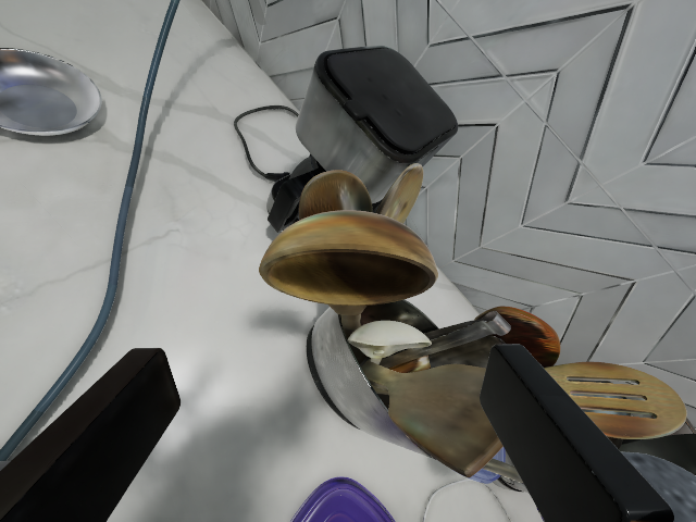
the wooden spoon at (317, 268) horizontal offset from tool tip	1.2cm to the left
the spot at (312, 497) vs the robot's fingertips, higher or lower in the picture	lower
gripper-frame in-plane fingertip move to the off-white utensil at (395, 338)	4.8cm to the right, 10.0cm down
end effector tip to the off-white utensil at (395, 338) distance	17.2cm
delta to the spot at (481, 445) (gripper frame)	6.2cm to the right, 6.0cm down, 0.7cm forward
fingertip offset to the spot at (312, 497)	3.8cm to the left, 32.9cm down, 12.6cm forward
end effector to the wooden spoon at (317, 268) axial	6.2cm
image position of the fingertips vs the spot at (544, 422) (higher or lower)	higher
